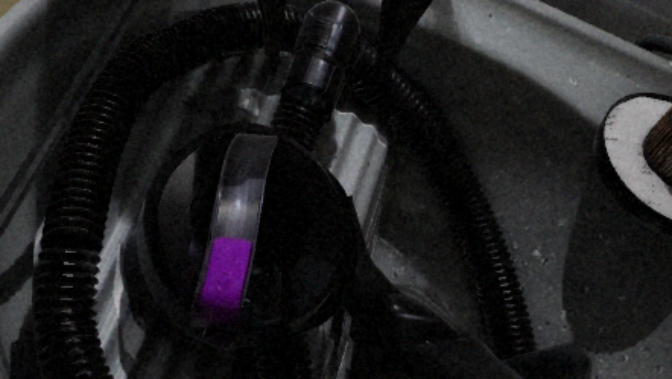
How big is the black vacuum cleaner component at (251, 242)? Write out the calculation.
Physical span ≈ 15.2 cm
Opposite edges: (146, 198), (351, 284)
Apparent span = sqrt((351 - 146)^2 + (284 - 198)^2) = 222 px
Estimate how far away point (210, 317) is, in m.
0.650
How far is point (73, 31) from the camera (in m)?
0.839
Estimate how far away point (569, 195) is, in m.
0.954
